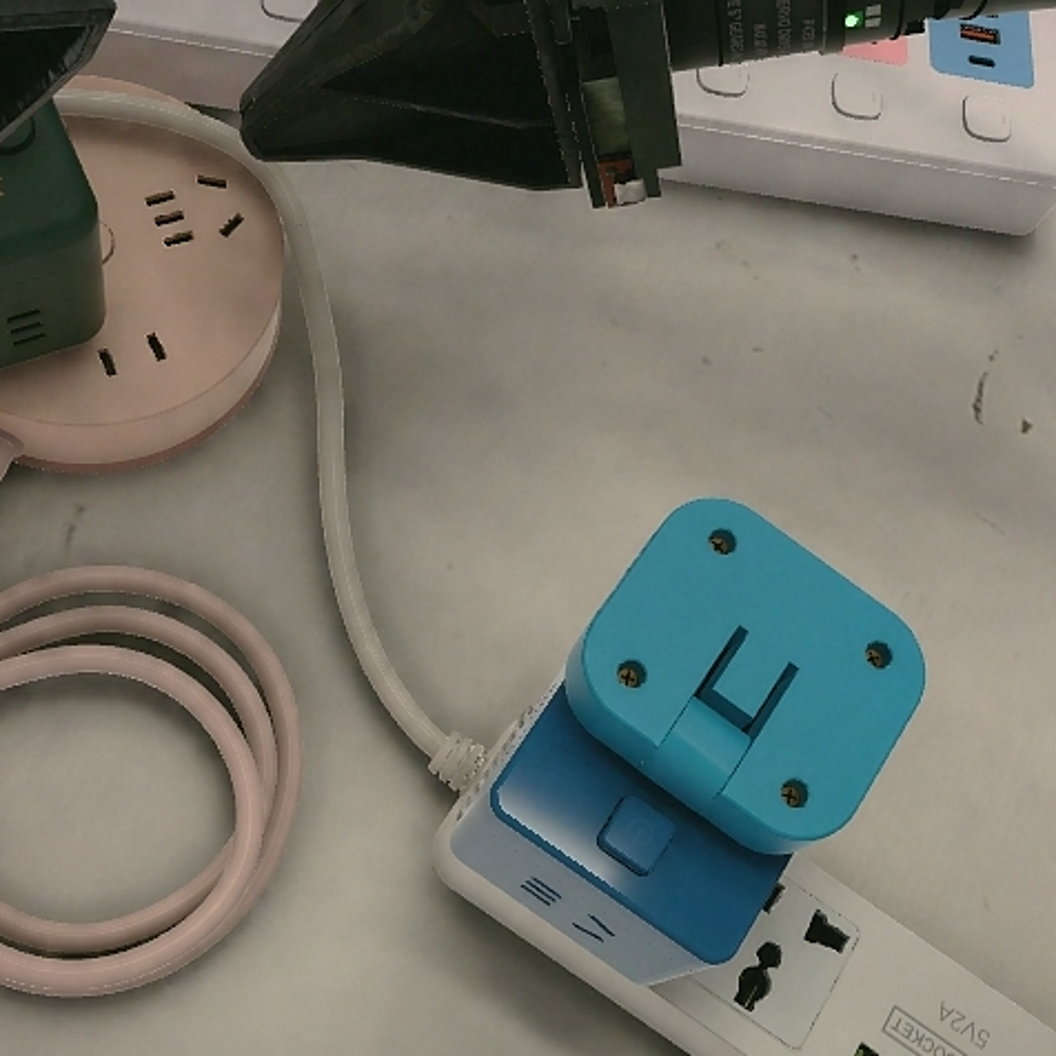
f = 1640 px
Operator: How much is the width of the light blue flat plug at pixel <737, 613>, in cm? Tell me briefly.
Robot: About 6.5 cm across.
